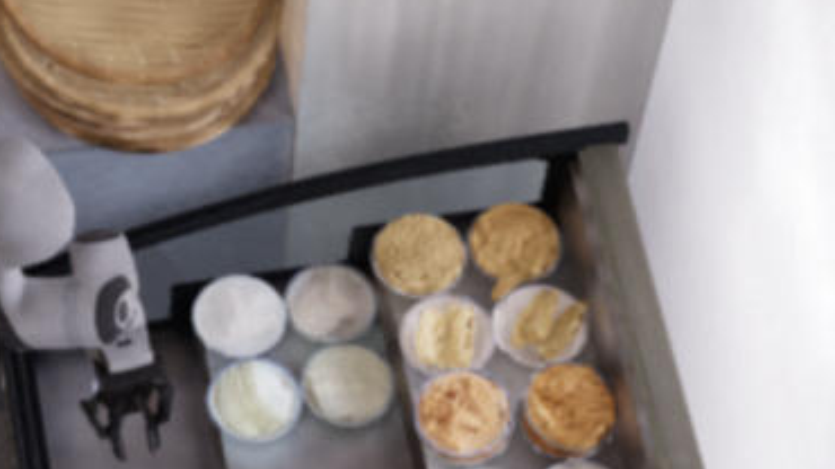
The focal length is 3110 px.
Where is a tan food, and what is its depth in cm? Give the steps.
Location: (423, 244)
Edge pixels: (374, 253), (462, 253)
Size in the image = 462 - 374 = 88 px
True size ≈ 12.8 cm
Distance from the camera = focal length * true size / size in the image = 3110 * 12.8 / 88 = 452.4 cm
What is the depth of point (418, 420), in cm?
436.6
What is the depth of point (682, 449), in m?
4.213
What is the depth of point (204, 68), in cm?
462.0
